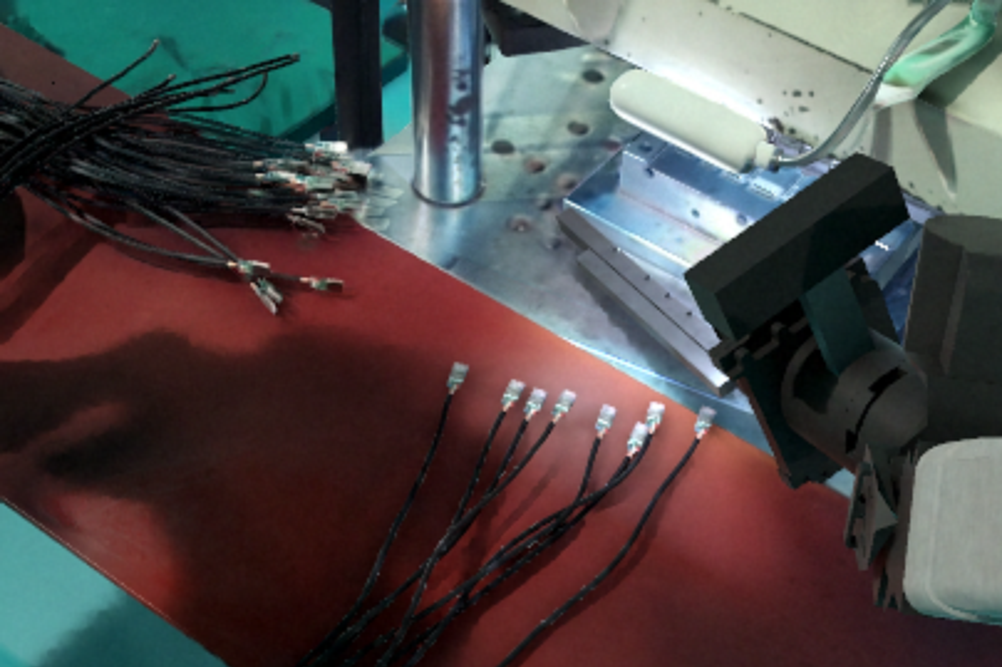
**In the real world, how wide is the white lamp at (x=643, y=97)? I need it in centimetres. Tell me briefly.**
For the white lamp at (x=643, y=97), the width is 2.7 cm.

